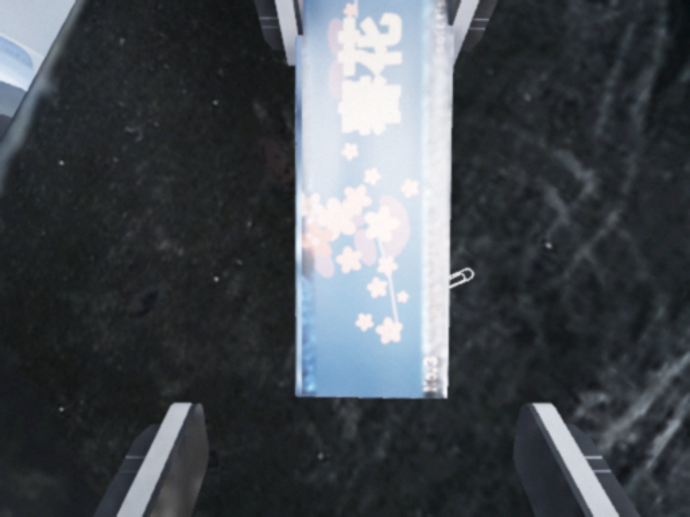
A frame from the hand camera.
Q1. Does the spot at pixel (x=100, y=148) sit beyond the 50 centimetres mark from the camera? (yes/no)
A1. no

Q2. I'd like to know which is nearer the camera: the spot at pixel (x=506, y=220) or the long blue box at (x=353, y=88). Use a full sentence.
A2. From the camera's viewpoint, the closer of the spot at pixel (x=506, y=220) and the long blue box at (x=353, y=88) is the long blue box at (x=353, y=88).

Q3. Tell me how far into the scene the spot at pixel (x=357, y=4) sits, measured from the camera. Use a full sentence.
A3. The camera depth at the spot at pixel (x=357, y=4) is 14.6 centimetres.

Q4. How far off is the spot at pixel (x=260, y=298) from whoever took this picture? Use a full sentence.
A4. The spot at pixel (x=260, y=298) has a depth from the camera of 30.1 centimetres.

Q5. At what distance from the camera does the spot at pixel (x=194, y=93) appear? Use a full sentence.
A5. Along the camera's viewing axis, the spot at pixel (x=194, y=93) is 28.8 centimetres out.

